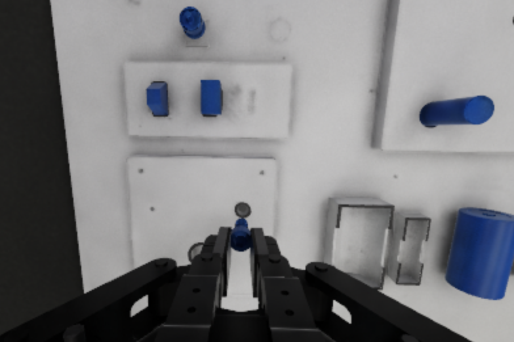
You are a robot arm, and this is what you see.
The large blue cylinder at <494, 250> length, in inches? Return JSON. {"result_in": 2.5}
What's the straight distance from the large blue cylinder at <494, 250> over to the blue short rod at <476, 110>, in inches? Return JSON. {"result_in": 4.0}
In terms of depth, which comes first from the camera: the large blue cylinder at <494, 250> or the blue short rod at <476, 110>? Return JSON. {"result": "blue short rod"}
